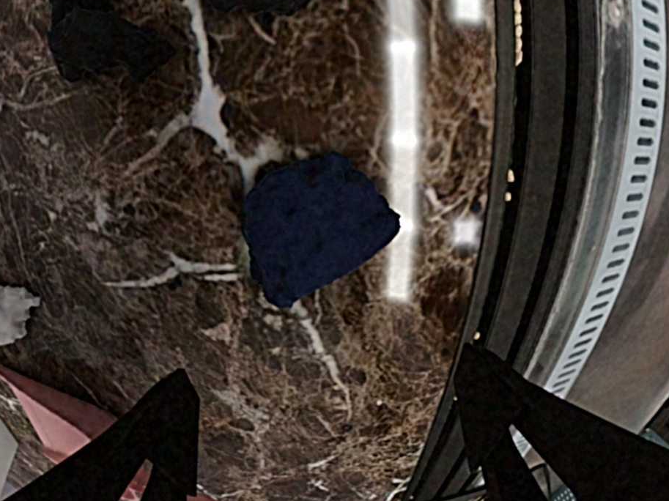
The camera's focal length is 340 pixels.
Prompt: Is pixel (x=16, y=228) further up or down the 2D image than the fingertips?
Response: up

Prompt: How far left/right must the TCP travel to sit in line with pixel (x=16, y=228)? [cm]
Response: left by 15.6

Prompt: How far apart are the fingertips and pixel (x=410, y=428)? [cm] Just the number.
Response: 16.4

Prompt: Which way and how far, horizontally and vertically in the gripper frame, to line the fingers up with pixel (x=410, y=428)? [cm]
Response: right by 6.8, down by 14.1

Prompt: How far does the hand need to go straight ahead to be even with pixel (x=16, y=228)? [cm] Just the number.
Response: 6.0

